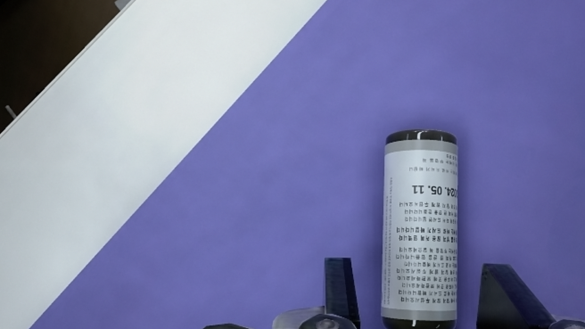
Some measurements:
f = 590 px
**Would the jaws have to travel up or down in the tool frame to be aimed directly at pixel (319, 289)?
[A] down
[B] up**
A

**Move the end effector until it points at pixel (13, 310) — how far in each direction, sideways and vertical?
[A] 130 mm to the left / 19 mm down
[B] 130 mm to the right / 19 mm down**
A

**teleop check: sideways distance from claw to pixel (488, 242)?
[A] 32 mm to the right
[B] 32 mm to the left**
A

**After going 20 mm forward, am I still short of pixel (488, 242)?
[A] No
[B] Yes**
B

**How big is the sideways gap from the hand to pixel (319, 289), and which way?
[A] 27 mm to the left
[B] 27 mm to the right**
A

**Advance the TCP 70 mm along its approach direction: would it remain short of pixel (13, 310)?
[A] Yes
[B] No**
B

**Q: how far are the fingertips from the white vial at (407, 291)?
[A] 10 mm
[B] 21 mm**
A

